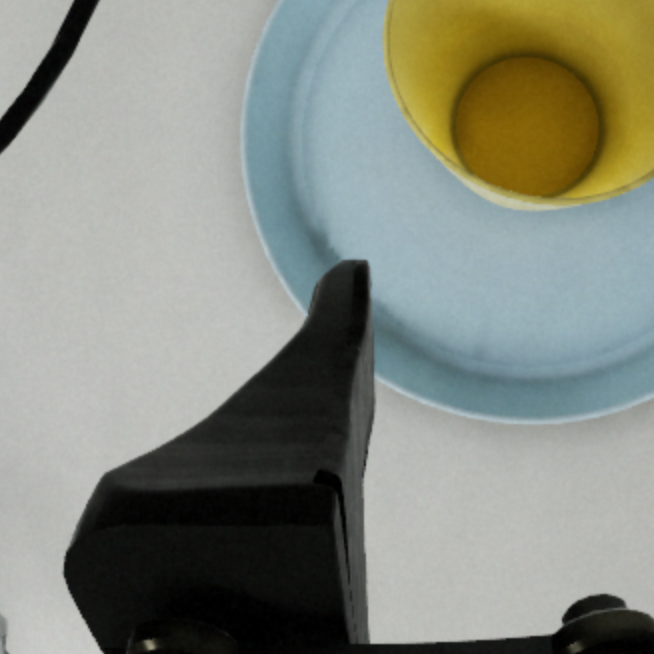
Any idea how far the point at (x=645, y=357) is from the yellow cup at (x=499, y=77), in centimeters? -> 10.3
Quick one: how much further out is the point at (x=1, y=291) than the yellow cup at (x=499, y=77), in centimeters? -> 4.3
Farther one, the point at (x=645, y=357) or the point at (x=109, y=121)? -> point at (x=109, y=121)
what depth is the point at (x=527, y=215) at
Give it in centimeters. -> 23.3
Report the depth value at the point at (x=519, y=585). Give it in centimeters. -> 23.9
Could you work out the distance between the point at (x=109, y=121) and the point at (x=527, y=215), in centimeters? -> 15.5
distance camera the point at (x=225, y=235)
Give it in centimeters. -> 25.5
